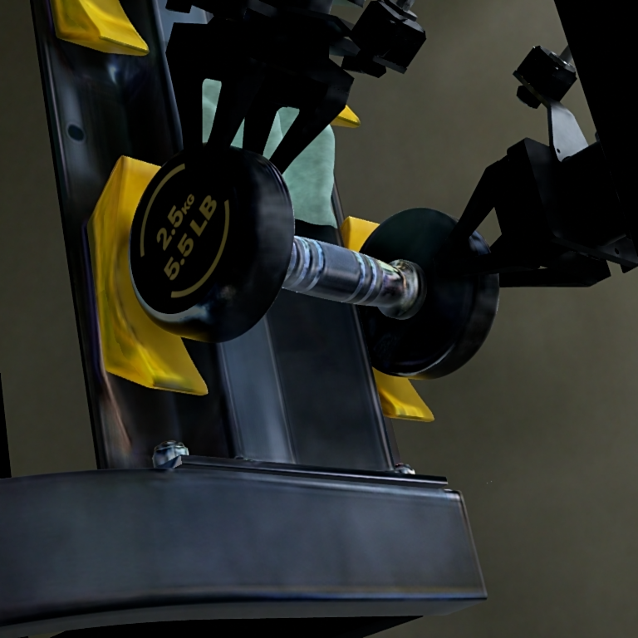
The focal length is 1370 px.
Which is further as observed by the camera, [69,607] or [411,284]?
[411,284]

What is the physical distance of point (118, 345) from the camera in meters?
0.77

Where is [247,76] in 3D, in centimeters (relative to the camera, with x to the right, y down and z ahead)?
(-3.7, -12.6, 70.8)

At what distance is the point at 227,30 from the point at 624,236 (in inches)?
10.20

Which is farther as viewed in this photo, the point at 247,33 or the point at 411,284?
the point at 411,284

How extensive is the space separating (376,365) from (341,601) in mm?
172

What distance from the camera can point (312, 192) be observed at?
2.926 feet

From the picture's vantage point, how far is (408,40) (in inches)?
26.67

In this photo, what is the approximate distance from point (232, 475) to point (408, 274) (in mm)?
191

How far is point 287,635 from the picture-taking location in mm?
906

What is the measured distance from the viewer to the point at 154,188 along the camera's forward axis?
0.77m

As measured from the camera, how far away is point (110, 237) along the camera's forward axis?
0.80 m

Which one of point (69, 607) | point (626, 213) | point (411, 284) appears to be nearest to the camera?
point (626, 213)

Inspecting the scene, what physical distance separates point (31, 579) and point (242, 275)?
18.7cm

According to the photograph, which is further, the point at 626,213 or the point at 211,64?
the point at 211,64

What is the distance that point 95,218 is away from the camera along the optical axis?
2.655ft

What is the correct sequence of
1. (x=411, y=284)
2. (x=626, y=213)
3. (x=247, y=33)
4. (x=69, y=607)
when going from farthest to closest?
1. (x=411, y=284)
2. (x=247, y=33)
3. (x=69, y=607)
4. (x=626, y=213)

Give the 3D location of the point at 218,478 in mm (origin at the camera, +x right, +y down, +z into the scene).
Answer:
(-55, 86, 745)

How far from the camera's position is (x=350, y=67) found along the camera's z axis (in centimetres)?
76.8

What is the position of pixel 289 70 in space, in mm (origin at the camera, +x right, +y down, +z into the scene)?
(-16, -132, 725)

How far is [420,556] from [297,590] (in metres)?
0.12

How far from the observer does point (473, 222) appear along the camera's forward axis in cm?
83.6

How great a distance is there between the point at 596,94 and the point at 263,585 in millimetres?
378
